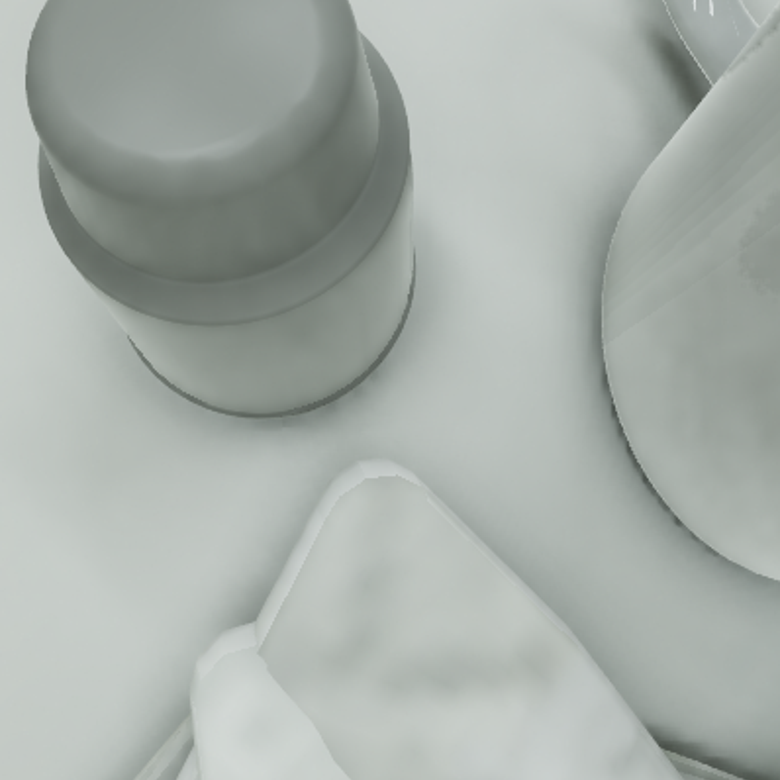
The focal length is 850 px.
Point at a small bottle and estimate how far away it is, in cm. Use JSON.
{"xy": [161, 153], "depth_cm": 6.3}
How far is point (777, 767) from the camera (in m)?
0.111
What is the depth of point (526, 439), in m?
0.125
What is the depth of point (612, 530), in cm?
12.1
